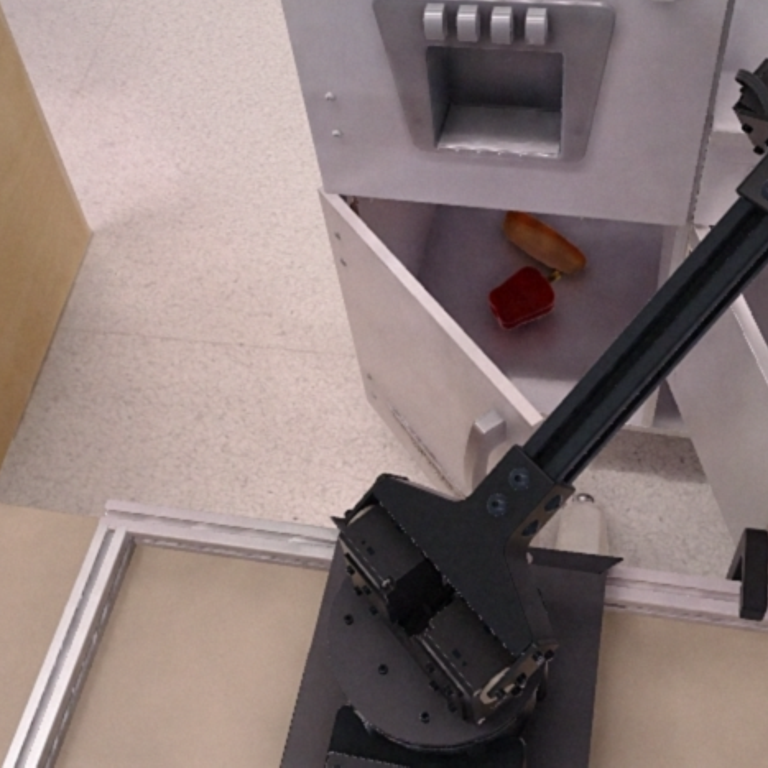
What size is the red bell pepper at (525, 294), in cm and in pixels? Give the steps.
Real span ≈ 6.3 cm
Endpoints: (490, 309), (550, 284)
Span in the image = sqrt((550 - 490)^2 + (309 - 284)^2) = 65 px
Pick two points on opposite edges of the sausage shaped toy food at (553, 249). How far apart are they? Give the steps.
Real span ≈ 9.9 cm
Endpoints: (504, 217), (583, 269)
Span in the image = sqrt((583 - 504)^2 + (269 - 217)^2) = 95 px
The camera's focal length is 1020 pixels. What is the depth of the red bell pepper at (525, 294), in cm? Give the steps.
Distance = focal length * real span / span in the image = 1020 * 6.3 / 65 = 98.9 cm
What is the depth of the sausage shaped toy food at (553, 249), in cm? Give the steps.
Distance = focal length * real span / span in the image = 1020 * 9.9 / 95 = 106.3 cm
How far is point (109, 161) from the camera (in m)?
1.365
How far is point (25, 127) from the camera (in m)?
1.128
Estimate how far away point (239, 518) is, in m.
0.609
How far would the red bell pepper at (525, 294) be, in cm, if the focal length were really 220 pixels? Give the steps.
Distance = focal length * real span / span in the image = 220 * 6.3 / 65 = 21.3 cm
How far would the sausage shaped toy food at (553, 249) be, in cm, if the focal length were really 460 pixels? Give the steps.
Distance = focal length * real span / span in the image = 460 * 9.9 / 95 = 47.9 cm
